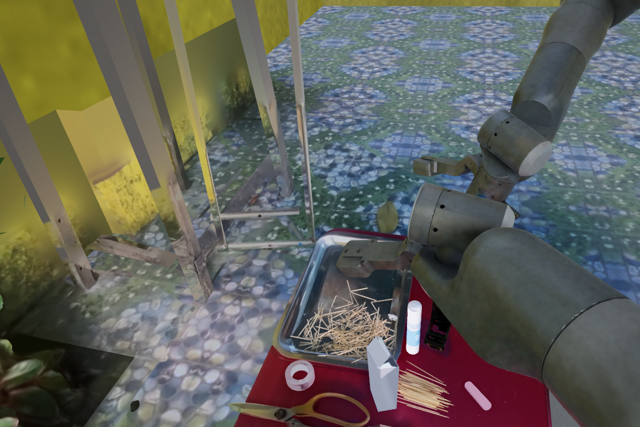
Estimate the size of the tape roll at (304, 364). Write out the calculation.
Physical size: about 4.6 cm
Edges: (299, 360), (299, 390)
Size in the image = 390 - 360 = 30 px
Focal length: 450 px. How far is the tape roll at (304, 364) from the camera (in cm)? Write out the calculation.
Depth = focal length * physical size / size in the image = 450 * 4.6 / 30 = 69.0 cm
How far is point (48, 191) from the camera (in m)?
1.311
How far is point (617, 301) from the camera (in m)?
0.261
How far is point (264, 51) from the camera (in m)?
1.289
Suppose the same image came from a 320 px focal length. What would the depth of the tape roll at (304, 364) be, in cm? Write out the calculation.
Depth = focal length * physical size / size in the image = 320 * 4.6 / 30 = 49.1 cm
